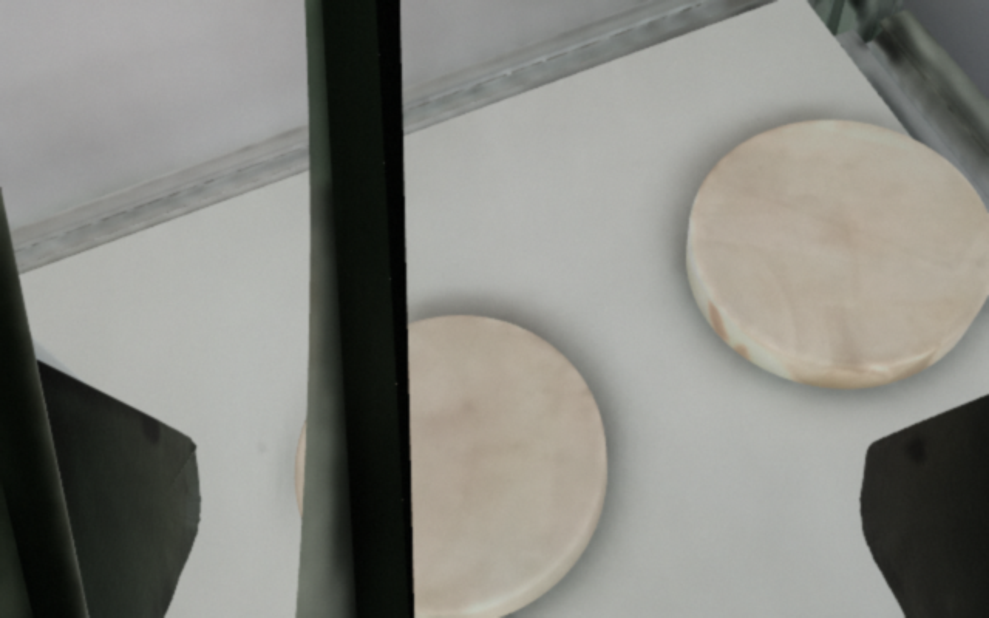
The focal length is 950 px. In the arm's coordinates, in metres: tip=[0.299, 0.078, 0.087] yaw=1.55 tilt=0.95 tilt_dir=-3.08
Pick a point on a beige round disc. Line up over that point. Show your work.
Beige round disc: pixel (884, 251)
Going straight down, the gripper lands: below the image
Error right in the image ≈ 0.092 m
Error up in the image ≈ 0.101 m
Image right, in the arm's axes = (cos(yaw), sin(yaw)) = (cos(1.55), sin(1.55)) = (0.021, 1.000)
Image up, in the arm's axes = (-sin(yaw), cos(yaw)) = (-1.000, 0.021)
Move = error right * image right + error up * image up = 0.092 * (0.021, 1.000) + 0.101 * (-1.000, 0.021) = (-0.099, 0.094) m
Target = tip + move = (0.299, 0.078) + (-0.099, 0.094) = (0.200, 0.172) m
Length of the move = sqrt((-0.099)^2 + 0.094^2) = 0.137 m
Already lined up (within 0.02 m)? 0.137 >= 0.02, so no
